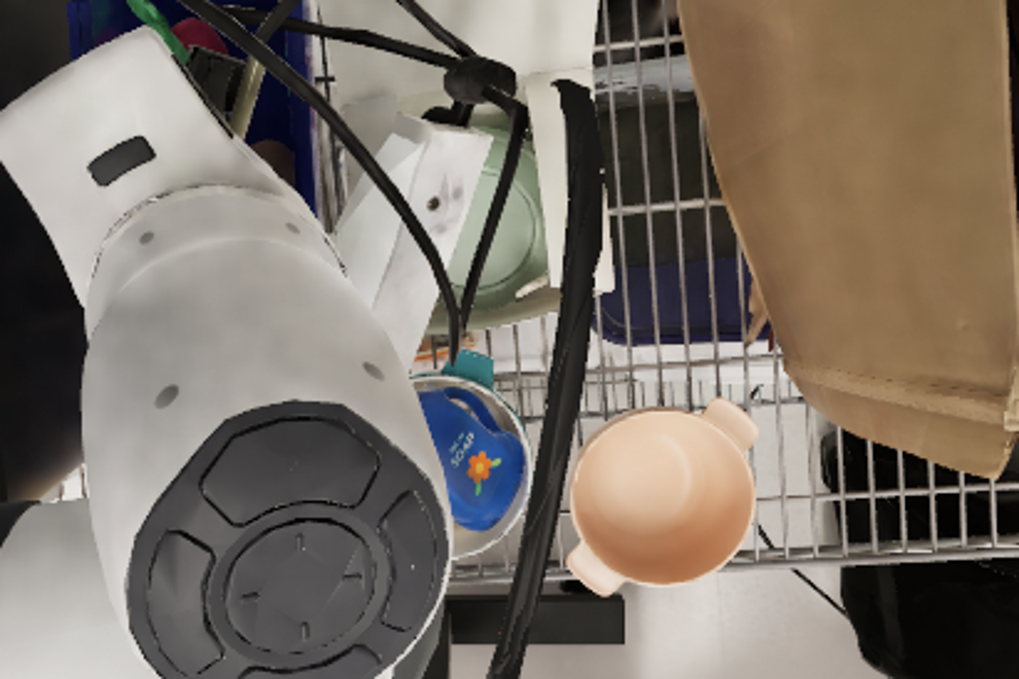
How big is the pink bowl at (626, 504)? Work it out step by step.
Real size: about 12.2 cm
Edge pixels: (568, 492), (755, 498)
Size in pixels = sqrt((755 - 568)^2 + (498 - 492)^2) = 187 px
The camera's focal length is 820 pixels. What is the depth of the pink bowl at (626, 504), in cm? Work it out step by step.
Distance from the camera = focal length * real size / size in pixels = 820 * 12.2 / 187 = 53.5 cm
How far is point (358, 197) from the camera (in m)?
0.324
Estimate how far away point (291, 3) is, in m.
0.297
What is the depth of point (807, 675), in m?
1.324
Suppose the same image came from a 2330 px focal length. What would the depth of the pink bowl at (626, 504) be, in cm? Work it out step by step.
Distance from the camera = focal length * real size / size in pixels = 2330 * 12.2 / 187 = 152.0 cm
